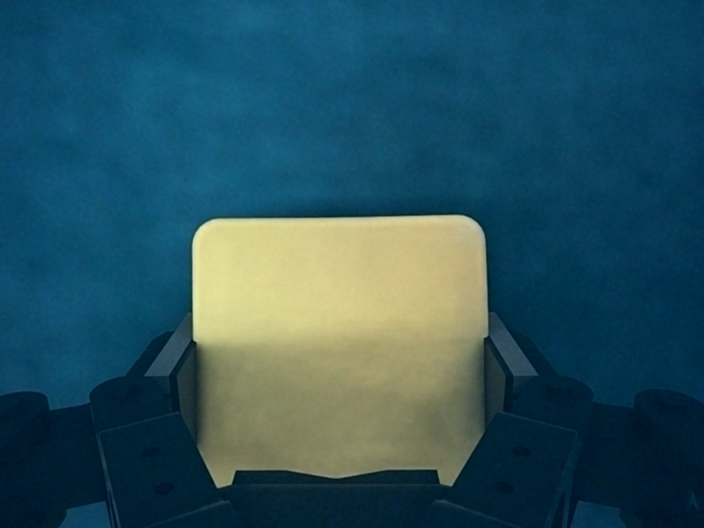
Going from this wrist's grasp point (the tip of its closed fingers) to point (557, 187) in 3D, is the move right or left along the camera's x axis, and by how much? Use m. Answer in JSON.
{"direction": "right", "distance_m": 0.062}

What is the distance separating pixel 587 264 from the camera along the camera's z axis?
171mm

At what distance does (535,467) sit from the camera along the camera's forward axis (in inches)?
3.17

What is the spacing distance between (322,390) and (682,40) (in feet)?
0.471

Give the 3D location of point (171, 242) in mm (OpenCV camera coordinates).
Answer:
(-52, -6, 172)

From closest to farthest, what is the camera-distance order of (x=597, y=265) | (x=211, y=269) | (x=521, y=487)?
(x=521, y=487) → (x=211, y=269) → (x=597, y=265)

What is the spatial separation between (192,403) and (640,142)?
0.465 ft

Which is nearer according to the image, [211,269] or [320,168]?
[211,269]

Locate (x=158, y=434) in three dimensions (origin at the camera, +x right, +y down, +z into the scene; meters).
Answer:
(-0.029, 0.025, 0.088)

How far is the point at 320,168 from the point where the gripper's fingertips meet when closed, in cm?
5.3

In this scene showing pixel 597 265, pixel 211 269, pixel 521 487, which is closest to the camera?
pixel 521 487

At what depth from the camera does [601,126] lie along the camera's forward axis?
172 mm

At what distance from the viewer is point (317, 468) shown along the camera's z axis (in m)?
0.134

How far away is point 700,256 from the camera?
0.560ft

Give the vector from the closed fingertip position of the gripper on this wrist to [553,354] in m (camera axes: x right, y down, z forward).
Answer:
(0.060, 0.004, 0.014)

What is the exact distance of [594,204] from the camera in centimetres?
17.1

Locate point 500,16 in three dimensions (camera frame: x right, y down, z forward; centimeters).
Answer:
(4.3, -7.2, 17.2)

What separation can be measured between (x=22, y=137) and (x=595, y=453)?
0.170 meters

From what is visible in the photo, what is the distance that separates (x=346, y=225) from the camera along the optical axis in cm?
13.5

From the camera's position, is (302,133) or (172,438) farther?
(302,133)

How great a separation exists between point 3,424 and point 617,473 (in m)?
0.107

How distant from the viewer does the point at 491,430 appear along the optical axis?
8.9 centimetres

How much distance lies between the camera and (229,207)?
17.2 centimetres

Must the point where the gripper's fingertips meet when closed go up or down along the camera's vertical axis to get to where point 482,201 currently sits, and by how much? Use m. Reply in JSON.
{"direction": "up", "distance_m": 0.040}

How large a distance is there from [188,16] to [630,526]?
16.8 centimetres

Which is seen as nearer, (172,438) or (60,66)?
(172,438)

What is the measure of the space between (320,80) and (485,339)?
0.089 metres
